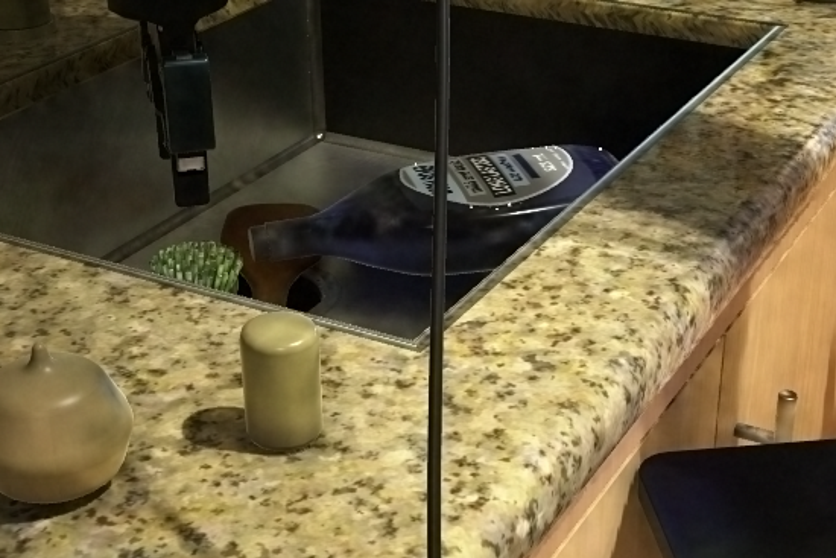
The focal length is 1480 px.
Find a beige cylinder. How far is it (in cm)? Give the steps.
Pixel: (277, 368)
Edge pixels: (277, 311), (286, 451)
Span in pixels = √((286 − 277)² + (451 − 311)²) = 140 px
Real span ≈ 5.3 cm
Depth = focal length × real span ÷ span in pixels = 1480 × 5.3 ÷ 140 = 56.0 cm
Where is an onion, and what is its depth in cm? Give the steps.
Pixel: (52, 431)
Edge pixels: (66, 352), (66, 500)
Span in pixels = 500 − 352 = 148 px
Real span ≈ 5.3 cm
Depth = focal length × real span ÷ span in pixels = 1480 × 5.3 ÷ 148 = 53.0 cm
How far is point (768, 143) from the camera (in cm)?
85.4
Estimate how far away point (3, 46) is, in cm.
100.5
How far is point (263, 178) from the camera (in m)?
1.201
